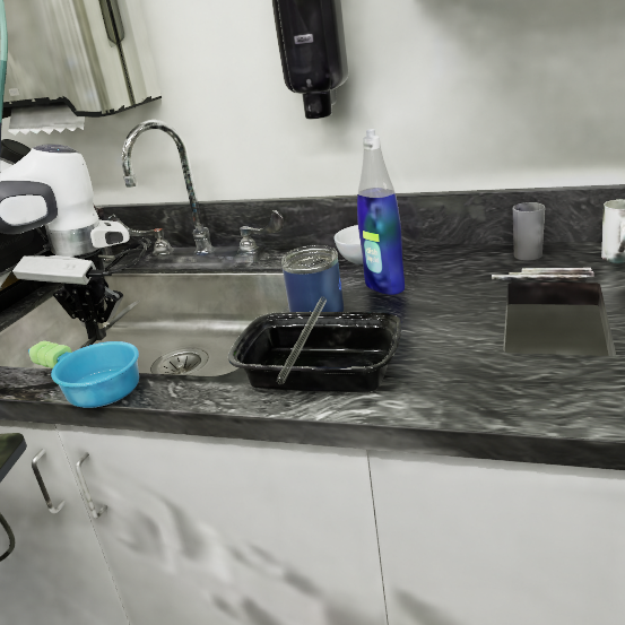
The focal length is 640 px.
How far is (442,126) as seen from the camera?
1.18 metres

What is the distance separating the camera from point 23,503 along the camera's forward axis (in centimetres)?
106.0

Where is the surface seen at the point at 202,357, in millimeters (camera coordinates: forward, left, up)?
(1292, 220, -91)

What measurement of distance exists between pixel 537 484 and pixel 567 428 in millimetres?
83

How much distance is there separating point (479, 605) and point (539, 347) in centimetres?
54.5

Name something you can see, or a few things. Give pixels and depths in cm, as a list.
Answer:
- dish soap bottle (375, 187): 101.2 cm
- blue round container (101, 376): 95.5 cm
- grey cup (529, 217): 109.6 cm

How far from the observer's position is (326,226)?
51.99 inches

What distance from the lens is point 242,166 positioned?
4.378 ft

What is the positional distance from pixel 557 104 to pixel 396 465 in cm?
71.4

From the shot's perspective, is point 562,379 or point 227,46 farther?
point 227,46

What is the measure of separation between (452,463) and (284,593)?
0.38 m

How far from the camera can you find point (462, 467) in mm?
767

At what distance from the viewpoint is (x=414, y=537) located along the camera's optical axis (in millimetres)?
842

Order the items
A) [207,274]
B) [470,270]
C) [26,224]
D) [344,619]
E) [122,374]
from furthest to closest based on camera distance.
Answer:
1. [207,274]
2. [470,270]
3. [26,224]
4. [344,619]
5. [122,374]

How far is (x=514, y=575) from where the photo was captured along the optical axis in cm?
82.2

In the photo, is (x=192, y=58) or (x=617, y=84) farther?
(x=192, y=58)

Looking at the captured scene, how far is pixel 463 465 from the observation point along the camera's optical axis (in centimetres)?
76.5

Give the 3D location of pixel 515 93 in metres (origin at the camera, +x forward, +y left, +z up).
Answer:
(1.118, -0.359, 0.387)
